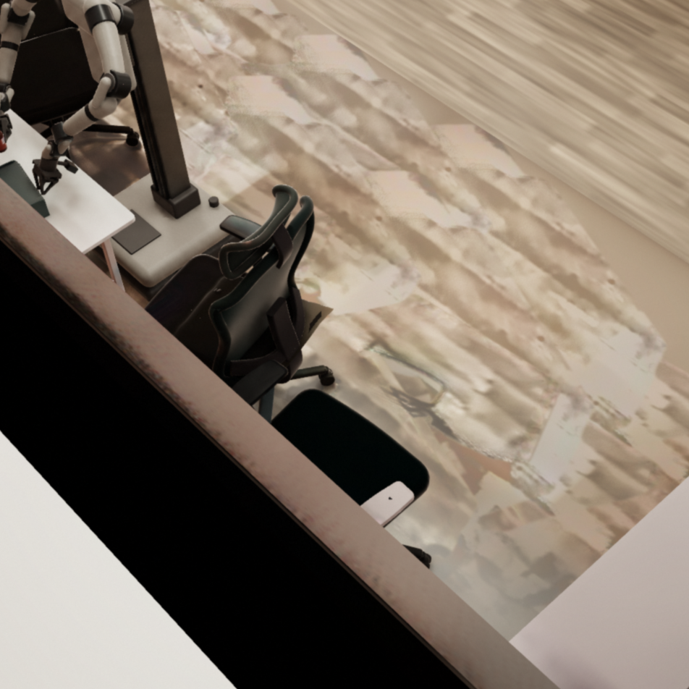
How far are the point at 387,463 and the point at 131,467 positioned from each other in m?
0.947

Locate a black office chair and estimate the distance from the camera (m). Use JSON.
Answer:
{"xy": [264, 310], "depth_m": 4.315}

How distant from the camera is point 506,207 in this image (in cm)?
545.1

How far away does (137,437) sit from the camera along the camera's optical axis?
10.727 ft

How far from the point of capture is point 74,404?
361.7 cm

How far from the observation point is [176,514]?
3435 millimetres

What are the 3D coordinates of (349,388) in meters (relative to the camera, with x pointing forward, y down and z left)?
(4.931, 0.163, -0.017)

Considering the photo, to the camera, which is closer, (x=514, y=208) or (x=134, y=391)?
(x=134, y=391)

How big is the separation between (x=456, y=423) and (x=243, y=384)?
982 mm

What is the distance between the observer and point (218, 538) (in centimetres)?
322.8

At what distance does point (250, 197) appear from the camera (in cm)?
559.3

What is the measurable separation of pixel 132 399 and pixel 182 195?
226.1 centimetres

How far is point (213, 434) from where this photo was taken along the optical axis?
3.077 meters

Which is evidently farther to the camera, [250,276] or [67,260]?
[250,276]

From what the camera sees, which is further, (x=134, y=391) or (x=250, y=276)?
(x=250, y=276)

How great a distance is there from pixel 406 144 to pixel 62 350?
2712 millimetres

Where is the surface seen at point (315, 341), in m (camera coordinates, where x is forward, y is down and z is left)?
(5.080, -0.010, 0.109)

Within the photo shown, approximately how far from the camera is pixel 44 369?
3663 mm
